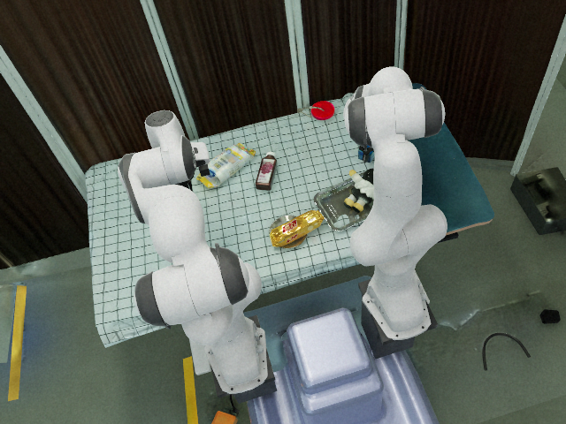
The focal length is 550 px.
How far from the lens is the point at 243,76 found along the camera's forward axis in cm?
208.8

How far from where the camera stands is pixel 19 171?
6.677 ft

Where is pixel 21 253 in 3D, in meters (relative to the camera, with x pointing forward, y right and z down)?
(2.471, -1.179, 0.189)

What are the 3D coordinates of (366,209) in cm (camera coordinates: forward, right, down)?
(188.0, 28.7, -0.8)

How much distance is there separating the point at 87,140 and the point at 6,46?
466 mm

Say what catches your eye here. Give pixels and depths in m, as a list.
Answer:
- gold snack package (292, 231): 1.799 m
- dark brown bottle (271, 168): 1.984 m
- plush doll (365, 188): 1.853 m
- red round disc (325, 107): 2.155 m
- dark case (546, 213): 2.493 m

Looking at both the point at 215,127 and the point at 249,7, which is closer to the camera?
the point at 249,7

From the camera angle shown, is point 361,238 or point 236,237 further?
point 236,237

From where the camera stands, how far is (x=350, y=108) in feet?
3.992

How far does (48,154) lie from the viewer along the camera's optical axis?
197.8 centimetres

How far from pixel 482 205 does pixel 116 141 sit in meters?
1.363

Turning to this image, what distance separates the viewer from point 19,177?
2056 millimetres

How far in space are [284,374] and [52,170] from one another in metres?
1.141

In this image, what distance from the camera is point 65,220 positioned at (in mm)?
2306

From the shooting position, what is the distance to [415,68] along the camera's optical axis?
232.3 cm

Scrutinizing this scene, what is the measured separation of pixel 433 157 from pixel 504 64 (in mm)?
634

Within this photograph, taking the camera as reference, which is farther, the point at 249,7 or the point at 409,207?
the point at 249,7

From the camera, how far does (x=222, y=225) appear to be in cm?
191.1
